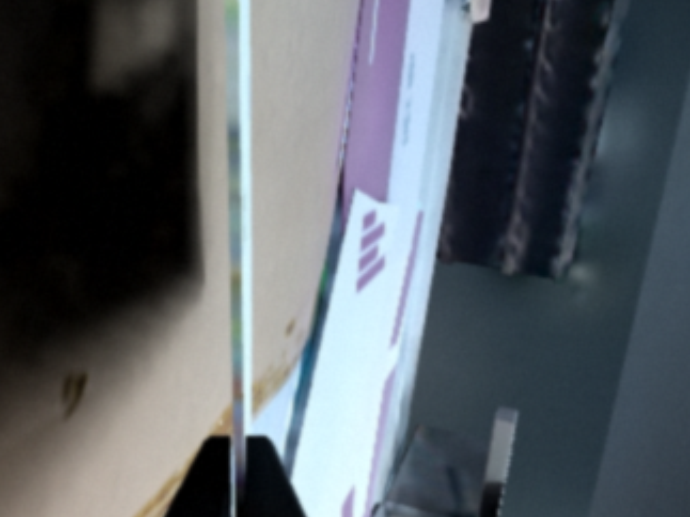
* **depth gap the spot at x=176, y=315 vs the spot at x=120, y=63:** 7.7 cm
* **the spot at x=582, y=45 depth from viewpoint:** 149.3 cm
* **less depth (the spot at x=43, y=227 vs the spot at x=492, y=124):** the spot at x=43, y=227
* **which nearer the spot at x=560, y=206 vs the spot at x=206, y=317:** the spot at x=206, y=317
